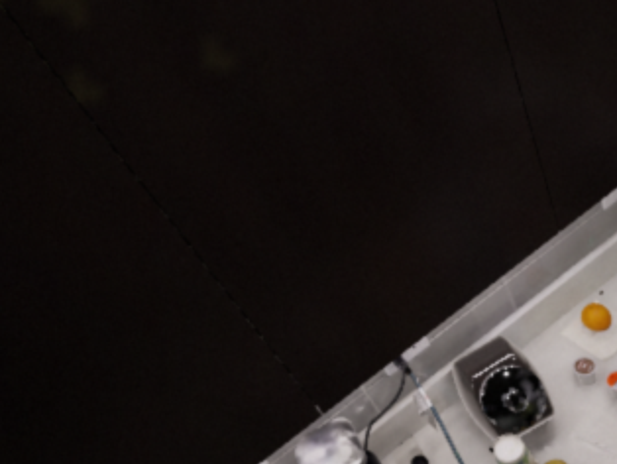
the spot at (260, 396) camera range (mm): 807
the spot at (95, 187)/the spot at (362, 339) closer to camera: spot at (95, 187)
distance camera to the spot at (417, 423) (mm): 1464
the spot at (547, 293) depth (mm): 1471
